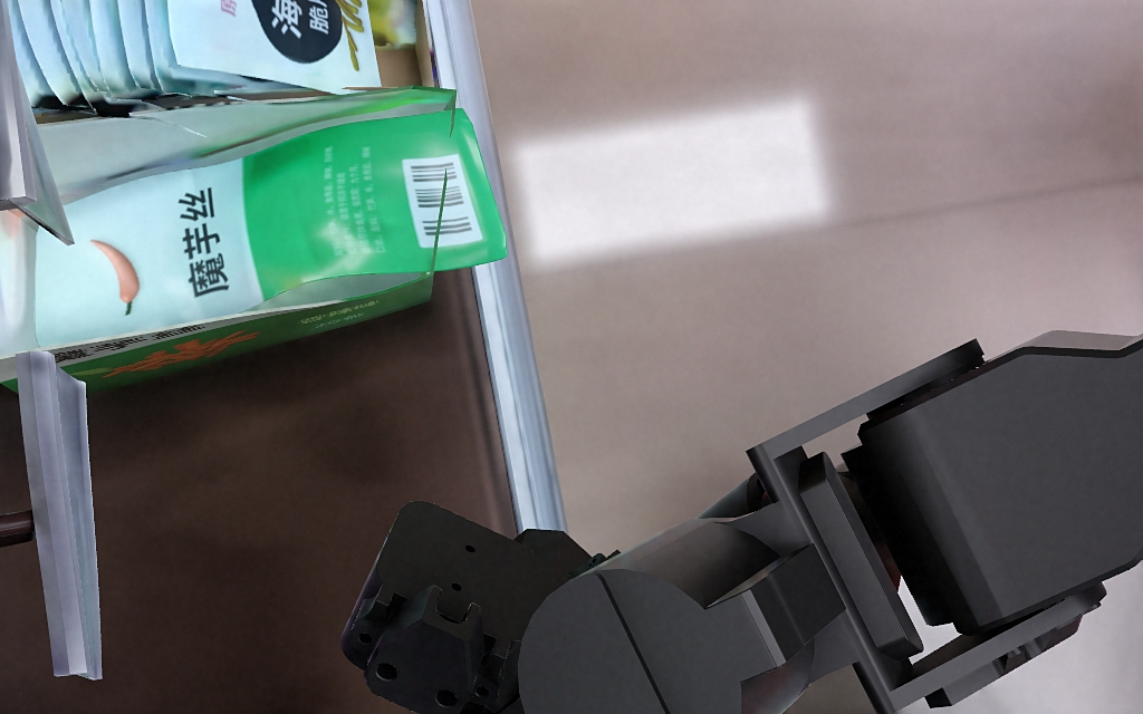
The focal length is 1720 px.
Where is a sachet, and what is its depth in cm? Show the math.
Pixel: (286, 209)
Edges: (35, 269), (488, 179)
Apparent size = √((488 − 35)² + (269 − 179)²) = 462 px
Physical size ≈ 17.2 cm
Depth = focal length × physical size ÷ apparent size = 1720 × 17.2 ÷ 462 = 64.0 cm
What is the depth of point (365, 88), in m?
0.660
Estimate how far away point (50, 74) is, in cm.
58.3
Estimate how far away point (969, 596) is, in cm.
44.0
